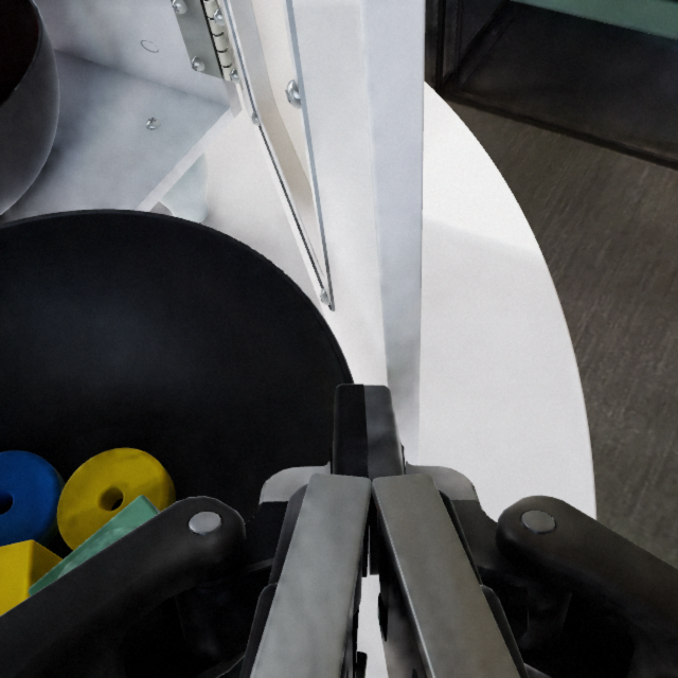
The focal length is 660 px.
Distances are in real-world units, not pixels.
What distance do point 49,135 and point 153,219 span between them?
16.9 centimetres

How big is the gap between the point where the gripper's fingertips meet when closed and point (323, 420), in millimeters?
37

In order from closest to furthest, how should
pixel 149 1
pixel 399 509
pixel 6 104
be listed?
pixel 399 509, pixel 6 104, pixel 149 1

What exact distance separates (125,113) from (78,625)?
34.9 cm

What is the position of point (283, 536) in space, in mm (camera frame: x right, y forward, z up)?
(-8, 99, -30)

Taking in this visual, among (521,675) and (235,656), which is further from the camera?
(235,656)

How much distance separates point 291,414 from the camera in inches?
8.08

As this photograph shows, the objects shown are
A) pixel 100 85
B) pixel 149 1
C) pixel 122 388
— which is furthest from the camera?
pixel 100 85

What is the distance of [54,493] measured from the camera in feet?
0.689

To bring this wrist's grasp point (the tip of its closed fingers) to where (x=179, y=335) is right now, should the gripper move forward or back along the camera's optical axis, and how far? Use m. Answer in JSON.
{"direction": "forward", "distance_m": 0.073}

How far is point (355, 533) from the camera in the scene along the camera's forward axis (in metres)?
0.091

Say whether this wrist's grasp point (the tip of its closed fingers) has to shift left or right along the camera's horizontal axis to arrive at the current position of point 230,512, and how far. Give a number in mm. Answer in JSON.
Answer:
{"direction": "left", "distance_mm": 22}

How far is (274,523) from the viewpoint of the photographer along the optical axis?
110mm

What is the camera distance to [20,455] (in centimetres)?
21.6

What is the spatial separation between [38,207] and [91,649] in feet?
1.012

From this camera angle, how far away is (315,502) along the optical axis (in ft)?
0.317

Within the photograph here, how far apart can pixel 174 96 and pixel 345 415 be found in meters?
0.309

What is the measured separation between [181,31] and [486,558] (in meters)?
0.325

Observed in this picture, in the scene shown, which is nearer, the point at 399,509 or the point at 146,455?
the point at 399,509

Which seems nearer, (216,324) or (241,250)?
(241,250)

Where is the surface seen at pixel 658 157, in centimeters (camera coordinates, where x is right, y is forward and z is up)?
(68.6, 142.8, 39.0)

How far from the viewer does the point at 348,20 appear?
3.60 inches

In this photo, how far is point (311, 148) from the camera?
0.545 feet

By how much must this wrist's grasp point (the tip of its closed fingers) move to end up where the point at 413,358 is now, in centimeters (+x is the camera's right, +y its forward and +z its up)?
(1.3, 1.0, 1.4)

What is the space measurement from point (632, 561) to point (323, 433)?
106mm

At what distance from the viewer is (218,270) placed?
0.202 meters

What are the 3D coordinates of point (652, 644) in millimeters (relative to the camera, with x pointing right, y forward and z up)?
(41, 87, -40)
